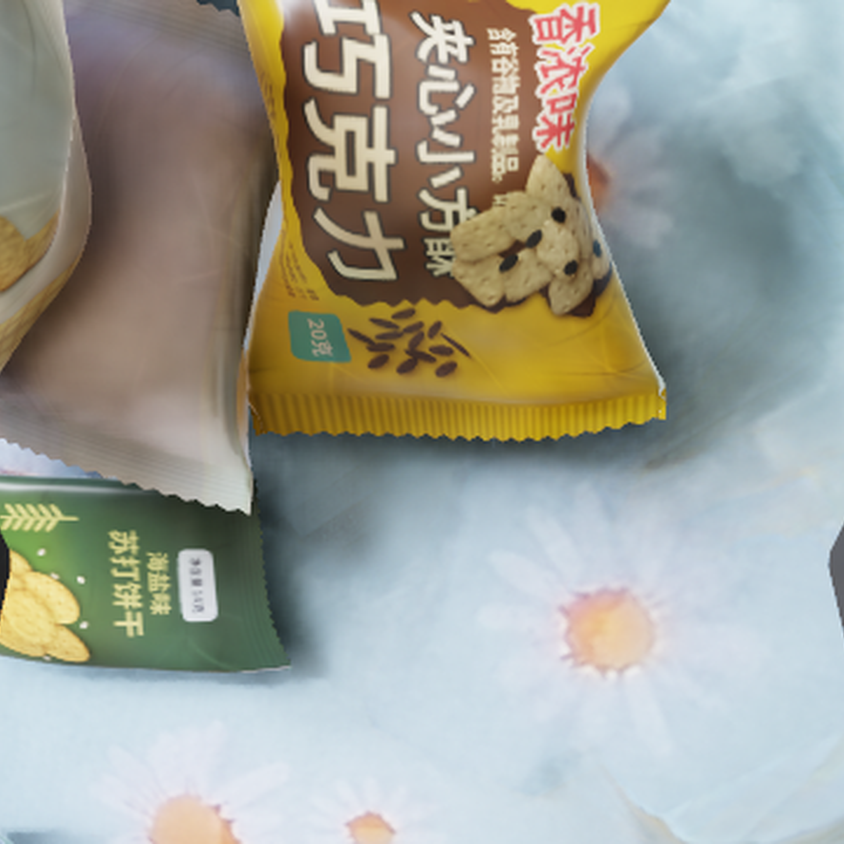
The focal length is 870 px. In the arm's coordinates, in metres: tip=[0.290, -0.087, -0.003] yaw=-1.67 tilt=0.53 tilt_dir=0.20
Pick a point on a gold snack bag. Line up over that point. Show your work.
Gold snack bag: at (486, 277)
Where the gripper would land: (488, 377)
Offset right in the picture ≈ 0.001 m
Offset up in the picture ≈ 0.021 m
Picture right, in the arm's axes = (cos(yaw), sin(yaw)) = (cos(-1.67), sin(-1.67)) = (-0.099, -0.995)
Picture up, in the arm's axes = (-sin(yaw), cos(yaw)) = (0.995, -0.099)
Move = offset right × picture right + offset up × picture up = 0.001 × (-0.099, -0.995) + 0.021 × (0.995, -0.099) = (0.021, -0.003) m
New position = tip + move = (0.290, -0.087) + (0.021, -0.003) = (0.311, -0.090) m
Length of the move = √(0.021² + (-0.003)²) = 0.021 m
Lined up before moving (within 0.02 m)? 0.021 ≥ 0.02, so no
